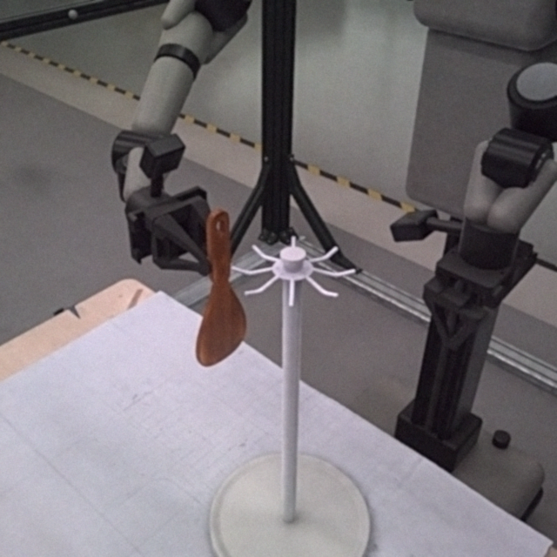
In three-dimensional space, how far apart are the brown wooden rice paddle at (218, 334) and the white hook stand at (277, 492)? -> 10.2 in.
Find the depth of the surface at (340, 298). -> 91.4 in.
Compute the depth of the surface at (426, 533) in camera coordinates. -> 33.7 in.
Estimate depth: the surface at (439, 538). -> 33.5 in.
Pick the nearer of the surface at (346, 247) and the white hook stand at (277, 492). -> The white hook stand at (277, 492).
whether the brown wooden rice paddle at (218, 334) is farther from the viewer than the surface at (497, 364)
Reply YES or NO. -> NO.
